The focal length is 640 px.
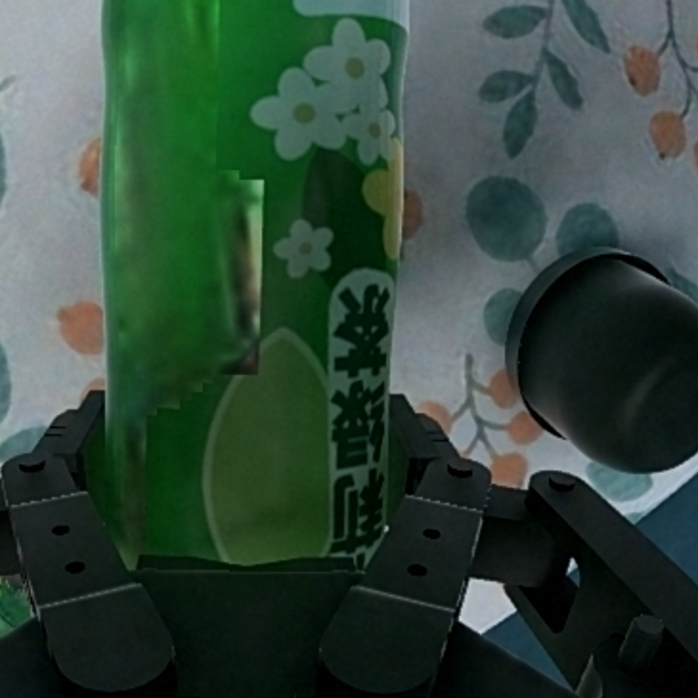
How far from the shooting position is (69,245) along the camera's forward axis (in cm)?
21.8

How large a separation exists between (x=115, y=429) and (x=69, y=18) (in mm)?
165

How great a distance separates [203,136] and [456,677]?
8.8cm

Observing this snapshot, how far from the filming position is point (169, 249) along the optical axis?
0.102 m

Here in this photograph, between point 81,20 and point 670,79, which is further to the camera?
point 670,79

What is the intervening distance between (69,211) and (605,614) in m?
0.211

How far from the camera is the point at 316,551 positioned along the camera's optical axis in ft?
0.375

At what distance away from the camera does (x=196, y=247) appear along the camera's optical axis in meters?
0.102

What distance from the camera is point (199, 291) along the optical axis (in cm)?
10.4

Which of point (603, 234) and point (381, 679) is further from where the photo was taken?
point (603, 234)

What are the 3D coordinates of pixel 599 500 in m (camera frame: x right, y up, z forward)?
(0.045, -0.026, 0.105)

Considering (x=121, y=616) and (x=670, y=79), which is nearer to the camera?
(x=121, y=616)

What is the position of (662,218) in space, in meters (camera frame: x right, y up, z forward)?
(0.139, 0.058, 0.255)

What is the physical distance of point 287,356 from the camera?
10.8 centimetres

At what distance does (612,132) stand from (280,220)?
7.64 inches

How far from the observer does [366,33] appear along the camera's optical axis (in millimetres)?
102

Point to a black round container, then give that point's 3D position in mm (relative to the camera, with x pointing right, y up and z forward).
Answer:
(639,381), at (97, -9, 198)

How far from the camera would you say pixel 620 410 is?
0.202m

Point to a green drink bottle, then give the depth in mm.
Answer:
[201,96], 99 mm
